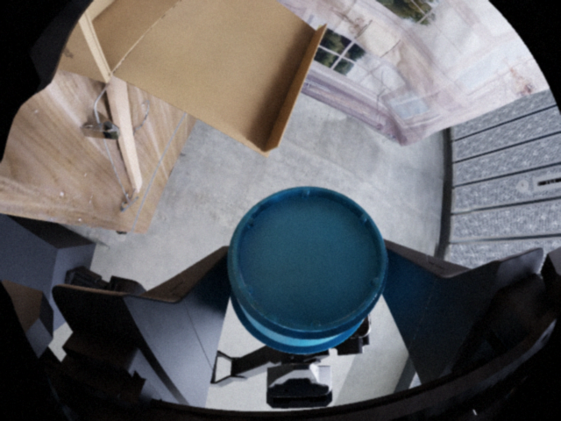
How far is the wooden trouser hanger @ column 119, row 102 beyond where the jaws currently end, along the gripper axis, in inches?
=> 6.0 inches
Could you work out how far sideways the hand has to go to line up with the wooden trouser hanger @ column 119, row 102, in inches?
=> left: 7.7 inches
